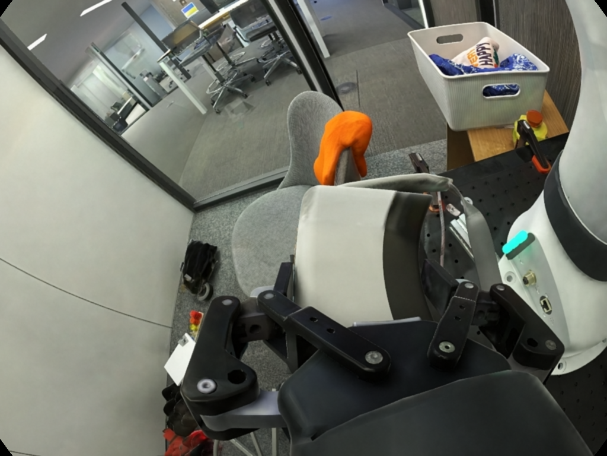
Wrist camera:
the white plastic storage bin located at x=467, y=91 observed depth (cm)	41.8
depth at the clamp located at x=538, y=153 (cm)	28.2
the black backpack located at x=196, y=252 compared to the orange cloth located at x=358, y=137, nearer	orange cloth
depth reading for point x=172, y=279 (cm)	165.6
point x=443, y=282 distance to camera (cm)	12.6
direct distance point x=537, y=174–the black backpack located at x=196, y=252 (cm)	164.6
